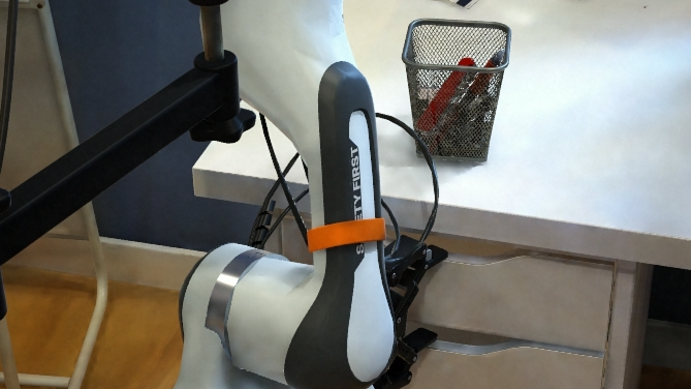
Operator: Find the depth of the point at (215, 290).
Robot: ~114.7 cm
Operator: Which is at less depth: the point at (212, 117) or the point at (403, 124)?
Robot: the point at (212, 117)
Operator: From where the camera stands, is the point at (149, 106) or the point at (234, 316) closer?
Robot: the point at (149, 106)
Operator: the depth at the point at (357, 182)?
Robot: ~109.3 cm
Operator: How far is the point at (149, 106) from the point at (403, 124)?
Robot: ~56.0 cm
